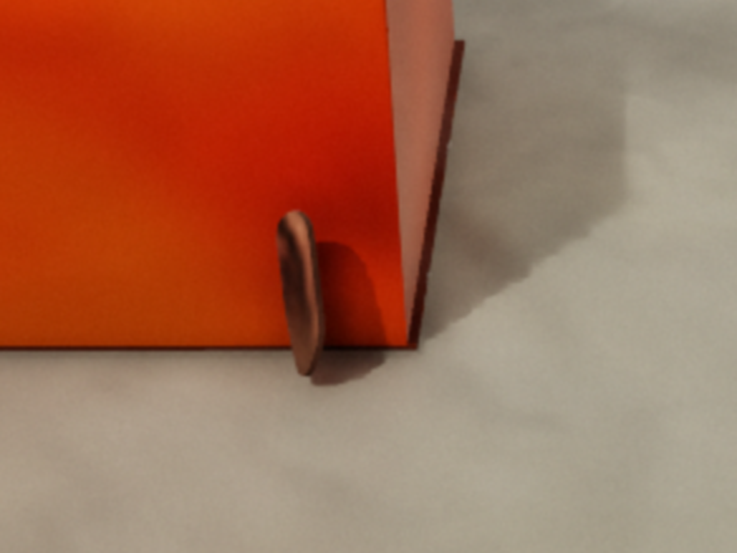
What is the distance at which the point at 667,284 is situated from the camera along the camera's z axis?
481 mm

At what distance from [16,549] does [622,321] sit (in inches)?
6.36

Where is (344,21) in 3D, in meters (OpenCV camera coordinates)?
(-0.005, -0.058, 0.422)

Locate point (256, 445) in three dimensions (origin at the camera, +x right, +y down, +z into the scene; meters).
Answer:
(-0.026, 0.039, 0.426)

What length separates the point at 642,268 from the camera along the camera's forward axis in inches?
19.26

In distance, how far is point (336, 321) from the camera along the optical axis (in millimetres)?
457

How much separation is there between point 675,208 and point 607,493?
13.9 cm

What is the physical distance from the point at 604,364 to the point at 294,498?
0.288ft

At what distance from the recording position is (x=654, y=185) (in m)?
0.533

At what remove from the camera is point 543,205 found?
52.6 cm

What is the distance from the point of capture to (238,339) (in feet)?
1.515

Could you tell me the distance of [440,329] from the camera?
1.535 feet

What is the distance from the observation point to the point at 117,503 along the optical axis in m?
0.409

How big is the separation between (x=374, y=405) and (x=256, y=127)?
71 mm

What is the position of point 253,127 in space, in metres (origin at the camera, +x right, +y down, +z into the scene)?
(-0.027, -0.035, 0.436)

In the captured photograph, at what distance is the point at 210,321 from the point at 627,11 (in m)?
0.261

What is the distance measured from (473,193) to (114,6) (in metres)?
0.148

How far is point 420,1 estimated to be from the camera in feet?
1.666
